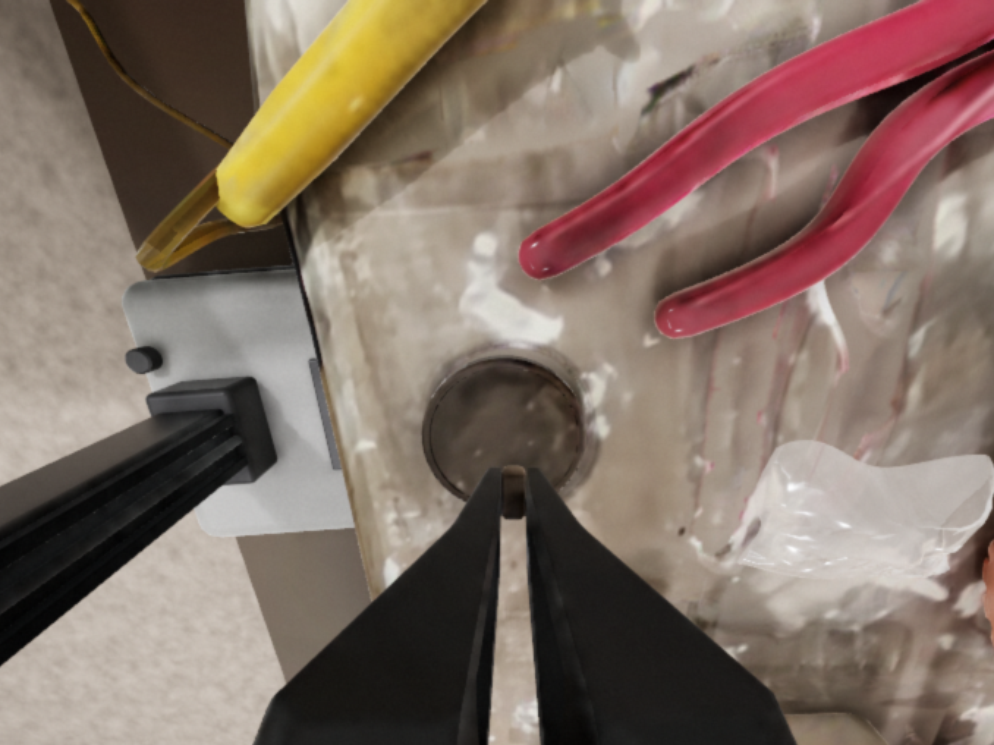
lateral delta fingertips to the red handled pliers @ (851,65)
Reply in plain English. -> Approximately 8.1 centimeters to the right.
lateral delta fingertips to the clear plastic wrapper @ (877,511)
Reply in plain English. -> Approximately 11.8 centimeters to the right.
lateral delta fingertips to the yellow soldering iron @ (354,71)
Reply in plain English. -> Approximately 3.5 centimeters to the left.
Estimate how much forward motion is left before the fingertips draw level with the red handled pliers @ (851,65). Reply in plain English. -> Close to 4.8 centimeters.
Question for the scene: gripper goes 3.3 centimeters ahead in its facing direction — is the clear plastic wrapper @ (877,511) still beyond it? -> no
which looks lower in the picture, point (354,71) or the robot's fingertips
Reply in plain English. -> The robot's fingertips are lower in the picture.
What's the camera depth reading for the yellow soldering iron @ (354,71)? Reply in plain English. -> I'd say 10.3 centimeters.
